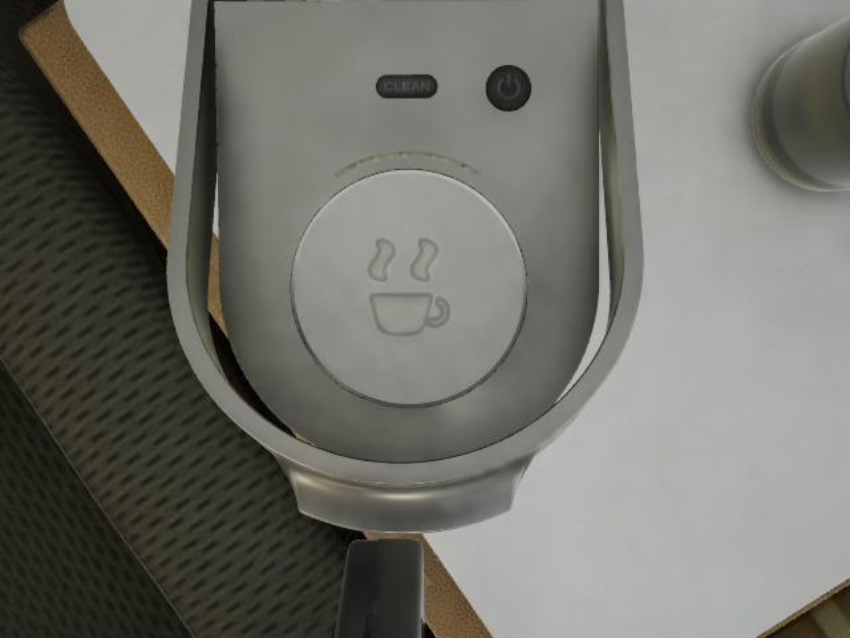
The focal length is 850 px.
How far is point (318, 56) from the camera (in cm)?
22.0
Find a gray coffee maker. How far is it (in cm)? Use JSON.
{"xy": [380, 212], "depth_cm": 22.1}
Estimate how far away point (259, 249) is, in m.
0.223
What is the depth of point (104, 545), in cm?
78.3
